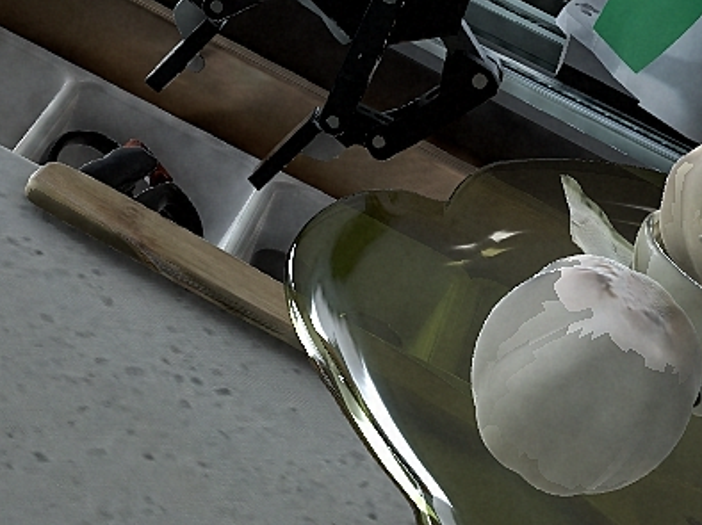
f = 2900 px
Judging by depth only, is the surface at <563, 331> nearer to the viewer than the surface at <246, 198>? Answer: Yes
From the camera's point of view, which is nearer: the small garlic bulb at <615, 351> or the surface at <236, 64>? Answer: The small garlic bulb at <615, 351>
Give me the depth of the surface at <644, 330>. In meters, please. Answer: About 0.600 m
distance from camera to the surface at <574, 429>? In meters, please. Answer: About 0.601 m
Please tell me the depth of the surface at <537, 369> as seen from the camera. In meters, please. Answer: About 0.600 m
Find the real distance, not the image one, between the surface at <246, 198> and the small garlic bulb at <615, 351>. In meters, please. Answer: About 0.650 m
